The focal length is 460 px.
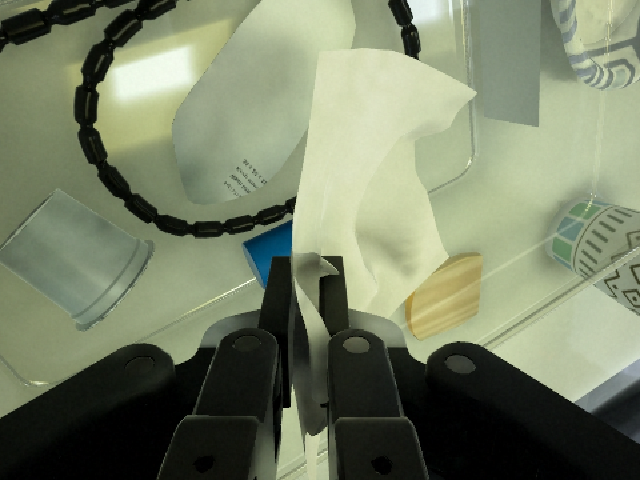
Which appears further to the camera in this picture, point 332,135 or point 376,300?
point 376,300

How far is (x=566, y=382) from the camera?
533 mm

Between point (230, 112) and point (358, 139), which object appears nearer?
point (358, 139)

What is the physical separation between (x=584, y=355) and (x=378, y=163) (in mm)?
492

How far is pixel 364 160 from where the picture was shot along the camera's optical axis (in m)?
0.15

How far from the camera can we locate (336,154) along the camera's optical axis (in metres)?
0.11

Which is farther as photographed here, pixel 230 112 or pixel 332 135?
pixel 230 112

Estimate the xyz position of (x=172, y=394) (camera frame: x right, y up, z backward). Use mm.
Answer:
(-27, -29, -85)

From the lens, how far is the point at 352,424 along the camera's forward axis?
0.07m

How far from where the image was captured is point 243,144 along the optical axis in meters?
0.23

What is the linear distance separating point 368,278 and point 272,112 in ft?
0.38

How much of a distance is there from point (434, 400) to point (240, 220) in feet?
0.59

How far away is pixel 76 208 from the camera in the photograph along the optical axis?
19.0 cm

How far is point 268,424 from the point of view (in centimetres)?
7.8

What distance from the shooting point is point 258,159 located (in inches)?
9.51

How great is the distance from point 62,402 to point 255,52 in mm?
185

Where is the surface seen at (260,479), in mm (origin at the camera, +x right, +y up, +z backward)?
(-9, -37, -70)

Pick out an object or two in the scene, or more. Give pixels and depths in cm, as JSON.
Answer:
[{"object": "white coffee pod", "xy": [99, 254], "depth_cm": 18.8}, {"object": "paper towel", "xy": [375, 90], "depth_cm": 11.5}]
